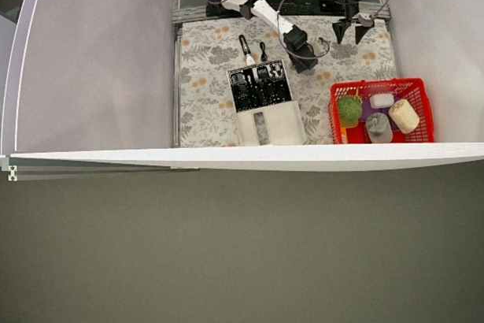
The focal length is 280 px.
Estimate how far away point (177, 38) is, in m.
1.39
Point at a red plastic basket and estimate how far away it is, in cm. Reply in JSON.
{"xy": [430, 128], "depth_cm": 97.4}
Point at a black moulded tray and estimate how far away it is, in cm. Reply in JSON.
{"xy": [253, 97], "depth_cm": 129.2}
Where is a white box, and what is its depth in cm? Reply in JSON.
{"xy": [271, 117], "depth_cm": 122.8}
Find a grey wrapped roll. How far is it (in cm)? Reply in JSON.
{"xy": [381, 128], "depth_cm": 105.1}
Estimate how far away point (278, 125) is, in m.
1.22
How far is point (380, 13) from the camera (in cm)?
125.0
